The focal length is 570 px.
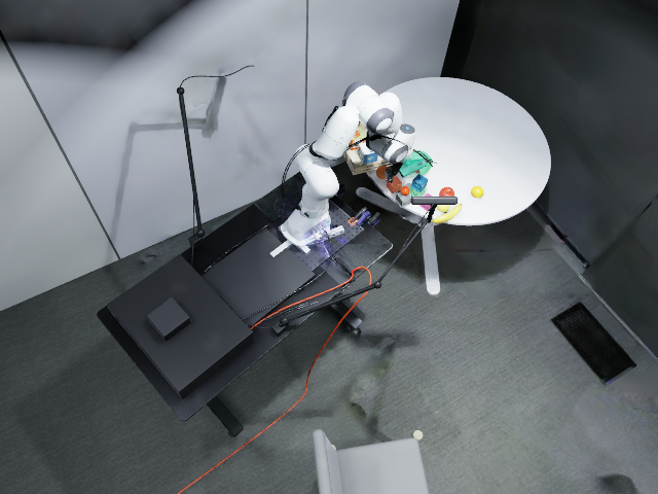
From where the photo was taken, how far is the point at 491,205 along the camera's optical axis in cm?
277.9

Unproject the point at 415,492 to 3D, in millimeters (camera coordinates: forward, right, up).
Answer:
(2348, 355, -1003)

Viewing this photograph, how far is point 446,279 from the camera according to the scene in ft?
11.149

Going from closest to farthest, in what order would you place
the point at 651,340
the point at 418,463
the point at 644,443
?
the point at 418,463, the point at 644,443, the point at 651,340

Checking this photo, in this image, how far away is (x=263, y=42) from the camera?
8.833 feet

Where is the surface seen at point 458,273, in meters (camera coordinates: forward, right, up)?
(3.424, 0.770, -0.156)

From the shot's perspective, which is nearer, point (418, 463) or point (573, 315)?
point (418, 463)

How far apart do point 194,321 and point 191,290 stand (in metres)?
0.138

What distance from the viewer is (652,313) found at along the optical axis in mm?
3053

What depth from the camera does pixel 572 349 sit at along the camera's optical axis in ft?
10.483

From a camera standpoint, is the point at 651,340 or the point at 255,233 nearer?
the point at 255,233

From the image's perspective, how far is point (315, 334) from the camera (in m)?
3.177

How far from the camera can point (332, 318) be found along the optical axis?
323.4 centimetres

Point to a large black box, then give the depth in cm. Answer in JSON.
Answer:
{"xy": [193, 354], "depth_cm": 215.6}

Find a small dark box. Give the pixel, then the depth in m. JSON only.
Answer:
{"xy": [177, 317], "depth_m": 2.179}

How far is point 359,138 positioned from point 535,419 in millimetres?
1708

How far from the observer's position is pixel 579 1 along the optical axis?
271.3cm

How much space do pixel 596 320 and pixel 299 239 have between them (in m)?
1.911

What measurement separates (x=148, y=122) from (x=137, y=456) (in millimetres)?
1610
